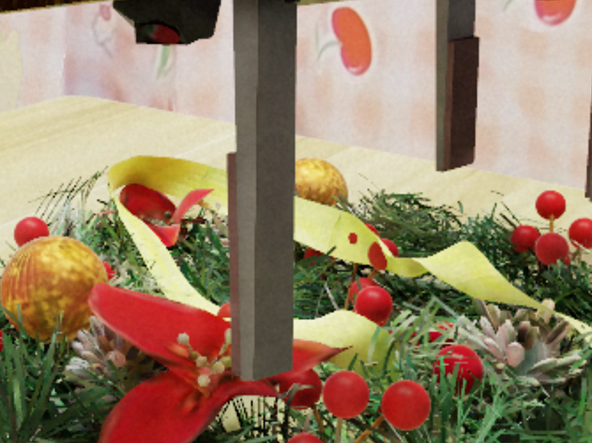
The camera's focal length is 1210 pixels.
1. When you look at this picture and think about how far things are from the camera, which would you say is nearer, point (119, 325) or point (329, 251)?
Looking at point (119, 325) and point (329, 251), what sits nearer the lens is point (119, 325).
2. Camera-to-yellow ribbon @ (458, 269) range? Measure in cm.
Seen from the camera, the yellow ribbon @ (458, 269) lies at a depth of 46.0 centimetres.
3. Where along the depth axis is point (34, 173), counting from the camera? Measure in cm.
The depth at point (34, 173) is 81.9 centimetres.
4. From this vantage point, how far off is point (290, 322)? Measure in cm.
The distance from the camera to point (290, 322) is 30.6 centimetres.
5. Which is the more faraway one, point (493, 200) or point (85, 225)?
Of the two, point (493, 200) and point (85, 225), the farther is point (493, 200).
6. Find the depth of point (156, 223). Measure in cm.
Looking through the camera, point (156, 223) is about 55.8 centimetres away.
